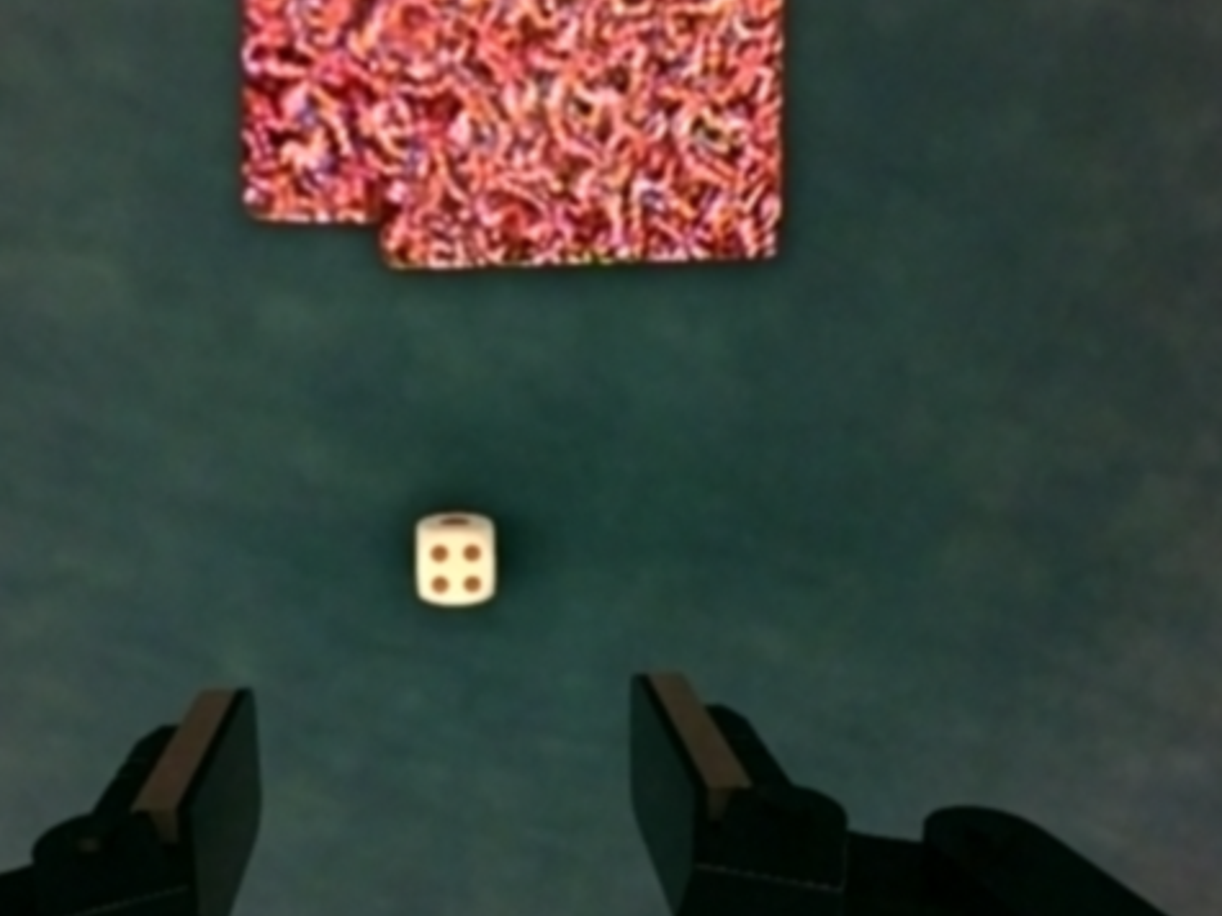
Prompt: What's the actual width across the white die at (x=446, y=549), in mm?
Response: 17 millimeters

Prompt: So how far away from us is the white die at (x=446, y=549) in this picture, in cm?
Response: 23.3 centimeters

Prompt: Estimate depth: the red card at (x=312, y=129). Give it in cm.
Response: 22.9 centimeters

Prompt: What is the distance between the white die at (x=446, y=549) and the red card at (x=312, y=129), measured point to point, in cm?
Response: 9.4 centimeters

